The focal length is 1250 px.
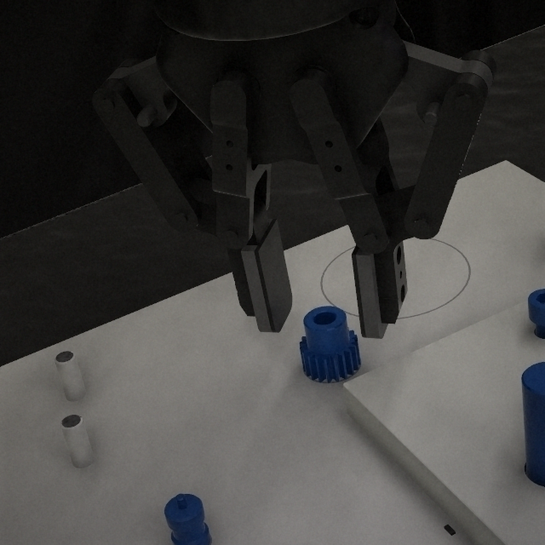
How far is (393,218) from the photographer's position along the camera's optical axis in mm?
418

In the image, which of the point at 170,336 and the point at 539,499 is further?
the point at 170,336

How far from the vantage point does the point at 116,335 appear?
0.513 metres

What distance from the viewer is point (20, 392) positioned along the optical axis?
49.0cm

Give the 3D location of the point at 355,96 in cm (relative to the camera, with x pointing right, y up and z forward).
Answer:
(2.6, 5.5, 39.2)

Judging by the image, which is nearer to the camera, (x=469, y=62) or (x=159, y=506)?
(x=469, y=62)

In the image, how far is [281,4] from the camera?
0.357 m

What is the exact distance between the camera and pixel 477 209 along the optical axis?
1.814 ft

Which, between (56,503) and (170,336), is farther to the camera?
(170,336)

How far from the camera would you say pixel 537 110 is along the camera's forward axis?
0.637 metres

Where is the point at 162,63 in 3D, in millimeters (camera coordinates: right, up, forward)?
(-36, 68, 408)

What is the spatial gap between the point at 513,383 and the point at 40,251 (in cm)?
25.8

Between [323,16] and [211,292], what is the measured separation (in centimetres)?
19.1

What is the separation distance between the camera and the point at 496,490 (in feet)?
1.266

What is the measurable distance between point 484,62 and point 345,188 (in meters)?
0.059

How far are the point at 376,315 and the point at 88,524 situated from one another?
0.400ft

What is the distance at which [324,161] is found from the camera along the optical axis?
1.319ft

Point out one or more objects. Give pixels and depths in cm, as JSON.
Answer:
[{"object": "small blue gear", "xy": [336, 358], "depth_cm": 46.3}, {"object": "small blue peg", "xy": [185, 520], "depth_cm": 39.3}]
